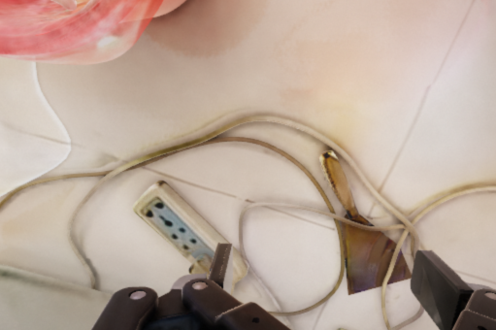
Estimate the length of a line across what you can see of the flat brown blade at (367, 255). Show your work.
Real span ≈ 6.3 cm
Endpoints: (344, 258), (393, 253)
Span in the image = √((393 − 344)² + (258 − 253)²) = 49 px
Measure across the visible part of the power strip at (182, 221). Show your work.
Real span ≈ 5.5 cm
Endpoints: (166, 239), (194, 209)
Span in the image = √((194 − 166)² + (239 − 209)²) = 41 px
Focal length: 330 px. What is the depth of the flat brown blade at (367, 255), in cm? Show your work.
Depth = focal length × real span / span in the image = 330 × 6.3 / 49 = 42.4 cm
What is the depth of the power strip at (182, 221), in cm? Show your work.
Depth = focal length × real span / span in the image = 330 × 5.5 / 41 = 44.3 cm
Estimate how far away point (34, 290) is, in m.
0.439
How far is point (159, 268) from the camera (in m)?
0.495
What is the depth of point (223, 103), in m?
0.383
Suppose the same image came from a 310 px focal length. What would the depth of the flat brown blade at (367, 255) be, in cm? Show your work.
Depth = focal length × real span / span in the image = 310 × 6.3 / 49 = 39.9 cm
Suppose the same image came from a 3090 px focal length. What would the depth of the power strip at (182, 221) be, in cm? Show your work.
Depth = focal length × real span / span in the image = 3090 × 5.5 / 41 = 414.5 cm
